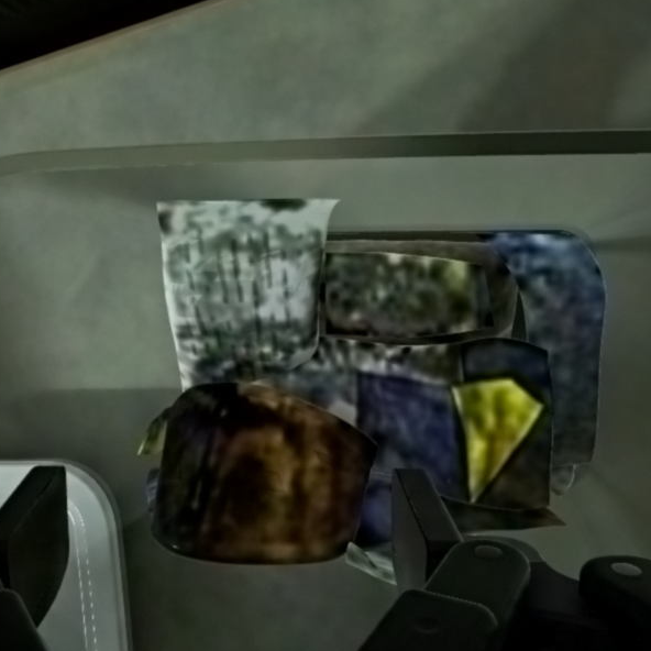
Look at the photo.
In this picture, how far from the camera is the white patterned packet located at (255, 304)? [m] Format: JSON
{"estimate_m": 0.21}
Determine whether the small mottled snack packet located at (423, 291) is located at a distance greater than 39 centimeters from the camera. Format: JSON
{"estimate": false}
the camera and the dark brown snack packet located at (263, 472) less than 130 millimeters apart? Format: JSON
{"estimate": false}
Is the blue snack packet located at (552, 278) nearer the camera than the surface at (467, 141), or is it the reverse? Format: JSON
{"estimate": "surface at (467, 141)"}
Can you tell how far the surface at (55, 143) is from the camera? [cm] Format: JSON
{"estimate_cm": 30}
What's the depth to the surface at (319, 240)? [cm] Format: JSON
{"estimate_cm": 20}
